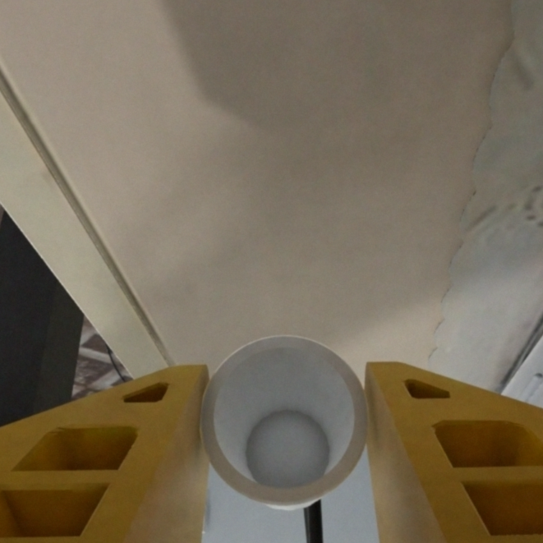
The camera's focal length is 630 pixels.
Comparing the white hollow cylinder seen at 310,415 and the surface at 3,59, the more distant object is the white hollow cylinder seen at 310,415.
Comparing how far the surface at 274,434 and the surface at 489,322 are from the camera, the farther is the surface at 489,322.
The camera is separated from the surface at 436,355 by 18.9 cm.
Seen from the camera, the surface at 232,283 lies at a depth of 15.2 cm.
